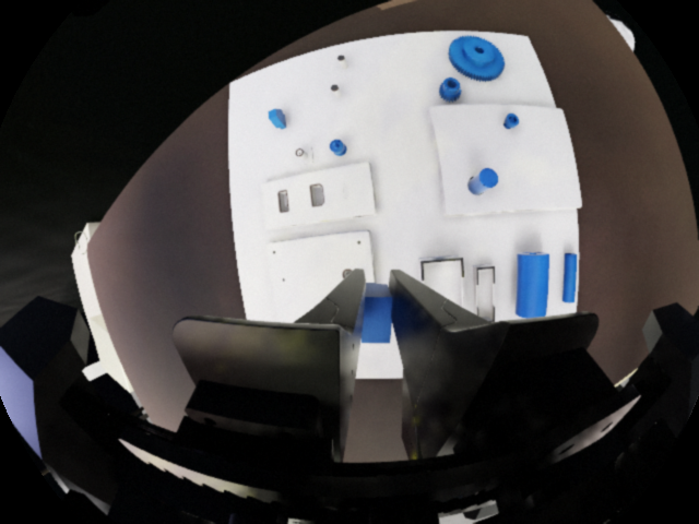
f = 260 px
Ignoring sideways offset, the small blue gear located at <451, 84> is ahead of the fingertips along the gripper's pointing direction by 15 cm.
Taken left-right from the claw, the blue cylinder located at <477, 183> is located 9 cm to the right.
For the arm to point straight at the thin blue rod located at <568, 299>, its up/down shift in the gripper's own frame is 6 cm down.
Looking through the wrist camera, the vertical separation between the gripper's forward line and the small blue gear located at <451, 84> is 13 cm up.
